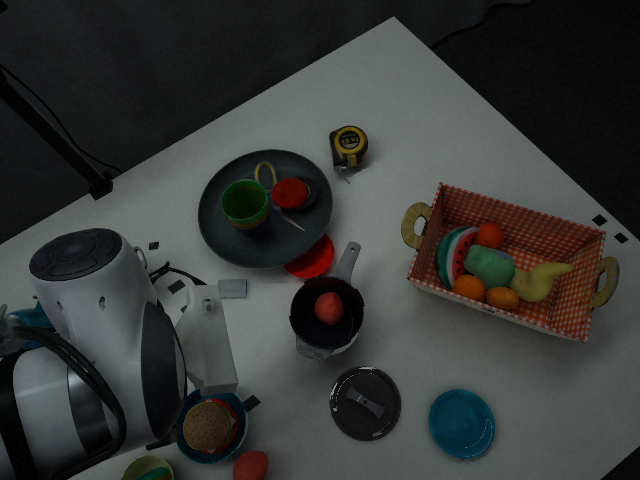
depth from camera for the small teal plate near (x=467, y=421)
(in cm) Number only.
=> 69.1
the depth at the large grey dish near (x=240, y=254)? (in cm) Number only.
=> 81.1
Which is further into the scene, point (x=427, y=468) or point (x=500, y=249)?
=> point (x=500, y=249)
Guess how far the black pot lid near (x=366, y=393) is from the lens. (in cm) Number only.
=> 71.0
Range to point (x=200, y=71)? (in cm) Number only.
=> 133.2
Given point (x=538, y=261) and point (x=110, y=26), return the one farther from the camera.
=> point (x=110, y=26)
